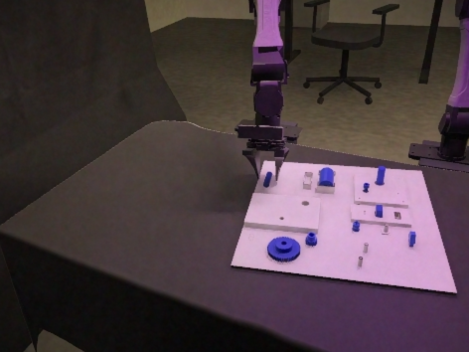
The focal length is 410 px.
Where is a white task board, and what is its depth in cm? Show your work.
Pixel: (343, 258)
Edge pixels: (247, 209), (440, 233)
Size in the image = sqrt((440 - 247)^2 + (233 - 209)^2) = 194 px
Actual size ≈ 38.2 cm
Distance = focal length * actual size / size in the image = 410 * 38.2 / 194 = 80.7 cm
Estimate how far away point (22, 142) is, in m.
1.552
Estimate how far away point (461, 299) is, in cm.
67.2
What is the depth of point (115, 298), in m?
0.795
